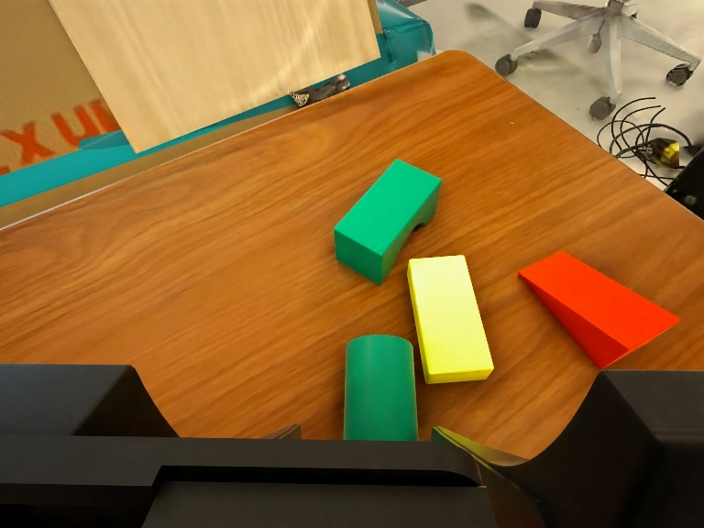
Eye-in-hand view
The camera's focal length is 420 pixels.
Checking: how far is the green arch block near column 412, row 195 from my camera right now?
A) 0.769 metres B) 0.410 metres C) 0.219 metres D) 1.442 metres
C)
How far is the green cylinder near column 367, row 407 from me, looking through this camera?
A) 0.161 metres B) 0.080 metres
A)
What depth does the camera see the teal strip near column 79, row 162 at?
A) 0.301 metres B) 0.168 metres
A)
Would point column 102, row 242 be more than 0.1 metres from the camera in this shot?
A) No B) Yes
B)
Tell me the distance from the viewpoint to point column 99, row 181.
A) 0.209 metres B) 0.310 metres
B)
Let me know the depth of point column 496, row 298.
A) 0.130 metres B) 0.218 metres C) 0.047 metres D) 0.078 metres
B)
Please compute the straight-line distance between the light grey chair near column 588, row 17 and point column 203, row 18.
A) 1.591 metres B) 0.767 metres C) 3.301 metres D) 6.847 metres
A)
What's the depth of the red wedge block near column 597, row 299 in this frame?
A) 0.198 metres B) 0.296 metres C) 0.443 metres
A)
